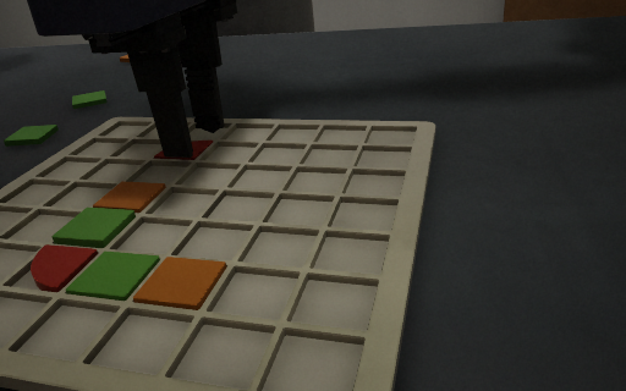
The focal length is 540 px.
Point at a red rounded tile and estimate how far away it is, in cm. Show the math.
Location: (65, 263)
Edges: (35, 284), (74, 246)
Size in the image = √((74 − 35)² + (284 − 246)²) = 54 px
Actual size ≈ 2.3 cm
Depth = focal length × actual size ÷ size in the image = 540 × 2.3 ÷ 54 = 23.0 cm
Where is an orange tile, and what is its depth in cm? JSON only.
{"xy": [175, 285], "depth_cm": 20.0}
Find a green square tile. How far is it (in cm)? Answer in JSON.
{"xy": [40, 136], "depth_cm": 37.0}
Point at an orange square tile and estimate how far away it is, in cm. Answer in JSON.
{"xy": [144, 192], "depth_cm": 27.1}
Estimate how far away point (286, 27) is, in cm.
71.6
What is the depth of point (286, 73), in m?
0.472
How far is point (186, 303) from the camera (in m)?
0.191
